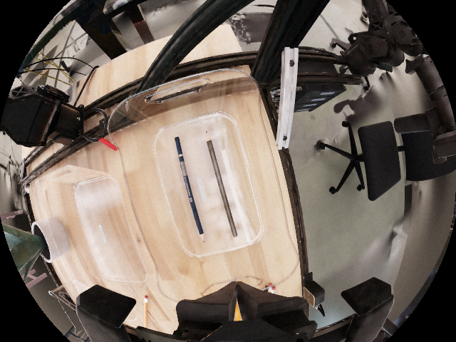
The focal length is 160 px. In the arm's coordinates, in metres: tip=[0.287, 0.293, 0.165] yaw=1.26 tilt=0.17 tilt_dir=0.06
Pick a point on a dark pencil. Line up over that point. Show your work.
Dark pencil: pixel (187, 188)
Where the gripper would land: (228, 235)
Offset right in the picture: about -0.061 m
Offset up in the picture: about 0.079 m
Picture right, in the arm's axes = (cos(yaw), sin(yaw)) = (cos(1.26), sin(1.26)) = (0.306, 0.952)
Picture up, in the arm's axes = (-sin(yaw), cos(yaw)) = (-0.952, 0.306)
Move = offset right * picture right + offset up * picture up = -0.061 * (0.306, 0.952) + 0.079 * (-0.952, 0.306) = (-0.094, -0.034) m
Target = tip + move = (0.287, 0.293) + (-0.094, -0.034) = (0.193, 0.259) m
Length of the move = sqrt((-0.094)^2 + (-0.034)^2) = 0.100 m
Lined up before moving (within 0.02 m)? 0.100 >= 0.02, so no
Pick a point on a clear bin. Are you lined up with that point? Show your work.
Clear bin: pixel (140, 127)
Where the gripper would land: (228, 235)
Offset right in the picture: about -0.124 m
Offset up in the picture: about 0.166 m
Picture right, in the arm's axes = (cos(yaw), sin(yaw)) = (cos(1.26), sin(1.26)) = (0.306, 0.952)
Picture up, in the arm's axes = (-sin(yaw), cos(yaw)) = (-0.952, 0.306)
Move = offset right * picture right + offset up * picture up = -0.124 * (0.306, 0.952) + 0.166 * (-0.952, 0.306) = (-0.196, -0.067) m
Target = tip + move = (0.287, 0.293) + (-0.196, -0.067) = (0.091, 0.226) m
Length of the move = sqrt((-0.196)^2 + (-0.067)^2) = 0.207 m
Lined up (within 0.02 m)? 0.207 >= 0.02, so no
